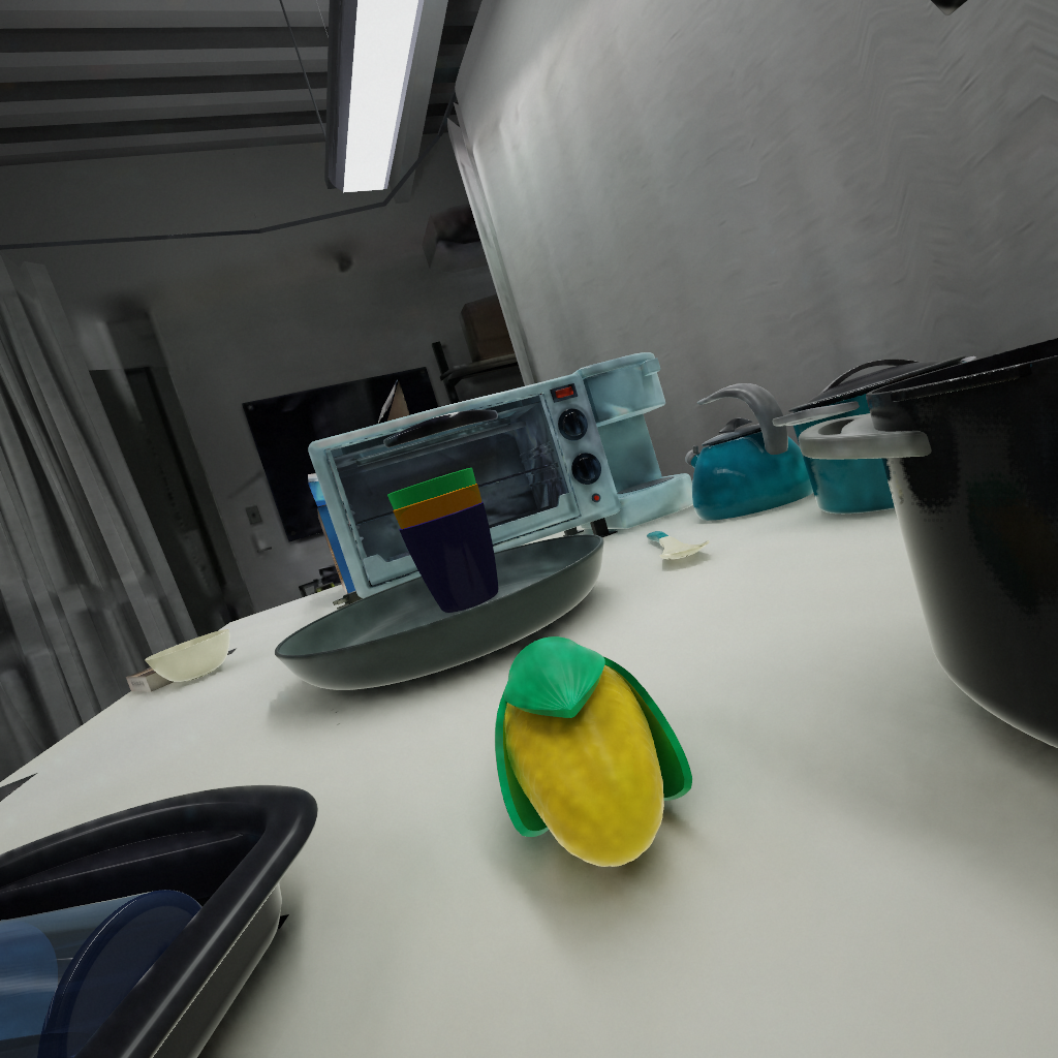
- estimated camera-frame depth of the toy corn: 11.9 centimeters.
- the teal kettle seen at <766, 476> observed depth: 49.6 centimeters.
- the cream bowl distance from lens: 56.2 centimeters.
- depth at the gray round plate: 31.5 centimeters.
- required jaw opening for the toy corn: 5.4 centimeters.
